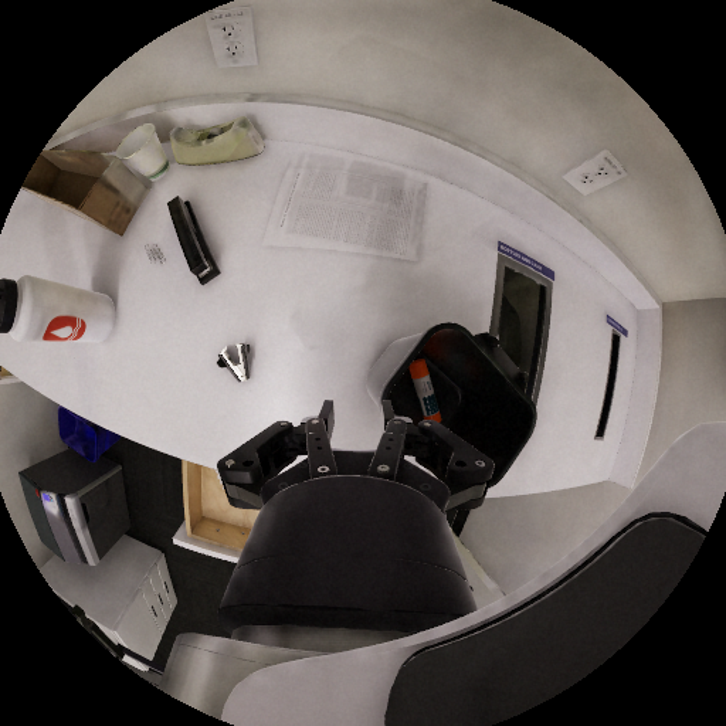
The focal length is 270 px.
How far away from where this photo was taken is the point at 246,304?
0.368 meters

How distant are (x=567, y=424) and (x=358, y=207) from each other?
2.139 feet

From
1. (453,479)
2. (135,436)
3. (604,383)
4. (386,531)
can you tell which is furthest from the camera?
(604,383)

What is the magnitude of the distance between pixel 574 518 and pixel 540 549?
221 millimetres

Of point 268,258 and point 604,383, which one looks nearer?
point 268,258

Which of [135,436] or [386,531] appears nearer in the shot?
[386,531]

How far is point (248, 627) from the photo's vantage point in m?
0.033

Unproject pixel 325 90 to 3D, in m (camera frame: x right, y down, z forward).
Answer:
(-0.058, -0.424, 0.252)

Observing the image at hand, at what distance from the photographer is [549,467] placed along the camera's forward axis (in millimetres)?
490

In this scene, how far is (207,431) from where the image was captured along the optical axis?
1.201 ft

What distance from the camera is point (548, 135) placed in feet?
0.745

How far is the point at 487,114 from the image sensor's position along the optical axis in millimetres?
240

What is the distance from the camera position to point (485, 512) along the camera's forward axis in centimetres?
117.8

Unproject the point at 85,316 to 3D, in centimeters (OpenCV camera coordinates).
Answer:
(-42.9, -7.1, 24.4)

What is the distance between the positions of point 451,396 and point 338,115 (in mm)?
504

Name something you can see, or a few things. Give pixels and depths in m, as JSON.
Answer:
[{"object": "printed paper sheet", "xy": [328, 211], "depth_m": 0.378}, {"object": "black stapler", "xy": [207, 272], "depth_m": 0.344}, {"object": "white cup", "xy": [151, 153], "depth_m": 0.244}, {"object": "cardboard box", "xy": [115, 209], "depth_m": 0.259}, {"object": "black staple remover", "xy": [243, 366], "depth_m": 0.357}, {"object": "white water bottle", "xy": [70, 315], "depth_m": 0.208}]

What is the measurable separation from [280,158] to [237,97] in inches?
5.93

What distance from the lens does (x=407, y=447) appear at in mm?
160
